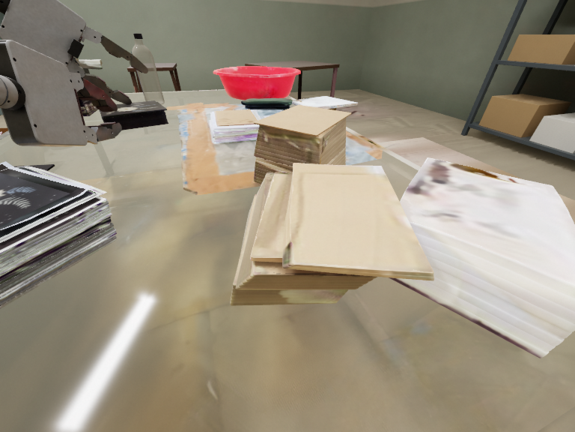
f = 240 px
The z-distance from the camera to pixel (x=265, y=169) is 0.466 m.
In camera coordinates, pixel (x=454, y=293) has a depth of 0.261 m.
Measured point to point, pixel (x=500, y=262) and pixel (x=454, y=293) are 0.058 m apart.
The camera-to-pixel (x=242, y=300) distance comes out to 0.262 m.
